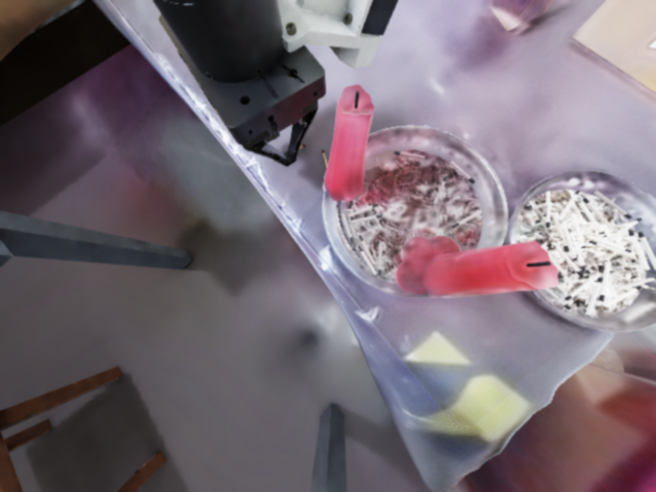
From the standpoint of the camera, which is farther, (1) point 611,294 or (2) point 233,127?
(1) point 611,294

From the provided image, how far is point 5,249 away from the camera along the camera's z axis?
0.238 meters

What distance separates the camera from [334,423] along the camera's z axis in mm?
484

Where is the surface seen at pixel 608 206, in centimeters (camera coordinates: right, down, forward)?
(26.4, -3.7, 19.6)

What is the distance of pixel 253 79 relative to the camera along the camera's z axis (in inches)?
4.65

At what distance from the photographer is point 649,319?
17.1cm

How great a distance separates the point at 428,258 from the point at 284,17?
6.94 inches

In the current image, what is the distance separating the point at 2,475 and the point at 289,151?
0.707 m

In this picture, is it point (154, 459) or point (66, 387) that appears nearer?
point (66, 387)

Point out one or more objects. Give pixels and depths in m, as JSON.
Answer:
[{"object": "low stool", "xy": [9, 416], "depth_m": 0.397}, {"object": "round dish", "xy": [641, 202], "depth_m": 0.192}]

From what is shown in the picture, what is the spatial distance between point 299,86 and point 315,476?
0.563 meters

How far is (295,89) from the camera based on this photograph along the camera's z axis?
0.116m

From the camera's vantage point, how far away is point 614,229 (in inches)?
7.49

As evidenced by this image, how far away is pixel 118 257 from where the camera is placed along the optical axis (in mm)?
440

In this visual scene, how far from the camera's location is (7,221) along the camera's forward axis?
29.0cm

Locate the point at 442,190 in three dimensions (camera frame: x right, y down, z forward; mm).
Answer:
(99, -48, 180)

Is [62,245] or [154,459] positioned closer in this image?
[62,245]

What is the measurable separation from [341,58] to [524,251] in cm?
18.0
